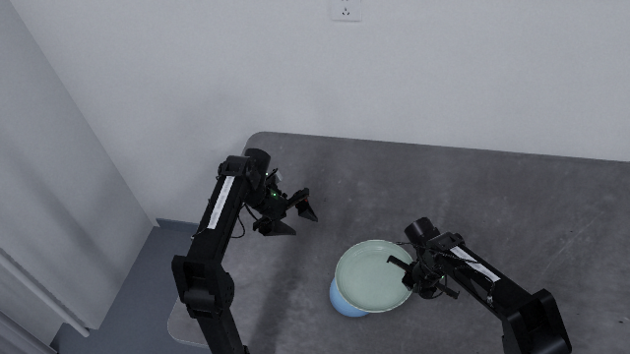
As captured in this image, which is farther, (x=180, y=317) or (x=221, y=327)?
(x=180, y=317)

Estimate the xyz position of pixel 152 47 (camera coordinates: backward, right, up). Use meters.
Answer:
(-1.594, -0.510, 0.405)

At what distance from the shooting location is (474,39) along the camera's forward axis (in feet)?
4.28

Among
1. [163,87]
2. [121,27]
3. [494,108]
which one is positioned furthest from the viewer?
[163,87]

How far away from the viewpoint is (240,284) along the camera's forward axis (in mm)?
1384

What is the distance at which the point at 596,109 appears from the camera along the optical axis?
54.39 inches

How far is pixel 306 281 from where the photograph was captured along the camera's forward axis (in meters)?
1.36

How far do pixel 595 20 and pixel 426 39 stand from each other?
0.39 m

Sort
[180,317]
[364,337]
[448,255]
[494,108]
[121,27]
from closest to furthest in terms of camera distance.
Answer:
[448,255], [364,337], [180,317], [494,108], [121,27]

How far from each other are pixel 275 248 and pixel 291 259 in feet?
0.21

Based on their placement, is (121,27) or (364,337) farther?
(121,27)

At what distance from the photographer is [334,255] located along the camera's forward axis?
1408 millimetres

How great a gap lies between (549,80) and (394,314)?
0.74 m

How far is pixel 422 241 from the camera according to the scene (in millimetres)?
1037

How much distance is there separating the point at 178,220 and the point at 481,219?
1.49m

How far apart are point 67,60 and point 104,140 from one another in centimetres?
39.9

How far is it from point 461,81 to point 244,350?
2.975 feet

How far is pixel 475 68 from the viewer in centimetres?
137.1

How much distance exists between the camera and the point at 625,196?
141.5cm

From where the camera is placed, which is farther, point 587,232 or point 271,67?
point 271,67

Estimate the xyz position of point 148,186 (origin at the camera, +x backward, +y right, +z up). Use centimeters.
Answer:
(-223.9, -73.4, -4.1)

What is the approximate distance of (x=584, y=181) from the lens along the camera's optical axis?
1.46 metres

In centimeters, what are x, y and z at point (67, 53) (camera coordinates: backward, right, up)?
(-170.7, -83.0, 41.4)
